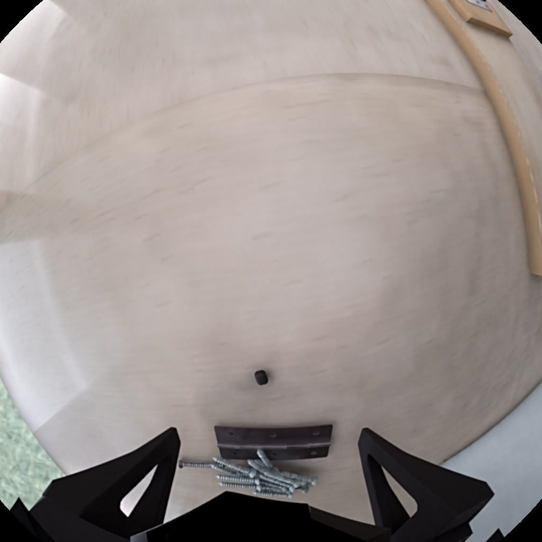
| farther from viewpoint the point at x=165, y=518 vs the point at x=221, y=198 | The point at x=165, y=518. |
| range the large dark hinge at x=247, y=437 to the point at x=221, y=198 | 14 centimeters. |
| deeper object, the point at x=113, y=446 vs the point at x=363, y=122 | The point at x=113, y=446. |
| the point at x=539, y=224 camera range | 9 centimeters. |
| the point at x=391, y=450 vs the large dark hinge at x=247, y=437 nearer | The point at x=391, y=450. |
